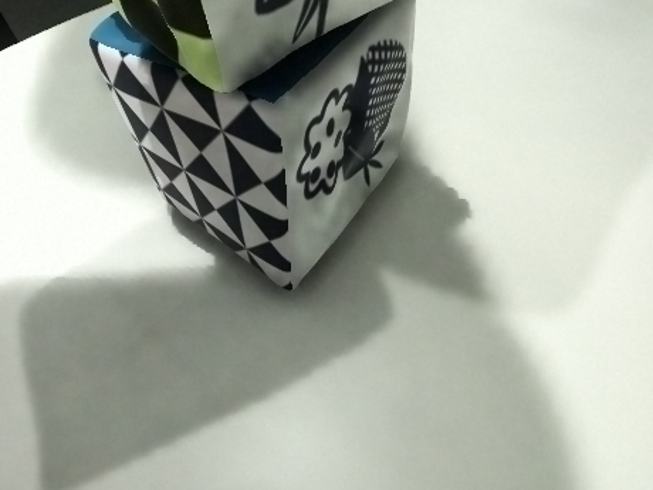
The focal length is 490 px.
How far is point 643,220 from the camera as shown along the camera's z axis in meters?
0.196

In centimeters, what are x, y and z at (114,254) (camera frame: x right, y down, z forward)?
(-8.9, 0.4, 19.9)

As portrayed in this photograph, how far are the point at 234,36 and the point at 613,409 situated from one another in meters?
0.152

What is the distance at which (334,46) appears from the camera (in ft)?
0.447

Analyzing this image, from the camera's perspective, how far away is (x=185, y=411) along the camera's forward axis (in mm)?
159

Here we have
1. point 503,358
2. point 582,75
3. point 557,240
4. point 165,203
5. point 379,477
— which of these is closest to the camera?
point 379,477

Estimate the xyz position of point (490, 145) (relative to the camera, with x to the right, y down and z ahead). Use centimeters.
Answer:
(7.1, -4.3, 22.4)

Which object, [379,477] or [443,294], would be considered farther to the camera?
[443,294]

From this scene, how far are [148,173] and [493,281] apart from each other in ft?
0.516

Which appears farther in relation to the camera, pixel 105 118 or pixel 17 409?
pixel 105 118

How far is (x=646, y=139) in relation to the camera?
22.1 centimetres

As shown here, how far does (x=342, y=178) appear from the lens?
0.173m

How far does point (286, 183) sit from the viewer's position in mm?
142

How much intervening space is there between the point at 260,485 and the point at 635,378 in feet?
0.396

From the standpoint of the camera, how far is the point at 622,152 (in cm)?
21.8

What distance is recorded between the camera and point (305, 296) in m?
0.183

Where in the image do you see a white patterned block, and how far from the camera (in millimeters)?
[277,175], 139 millimeters

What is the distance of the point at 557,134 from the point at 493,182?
41 millimetres
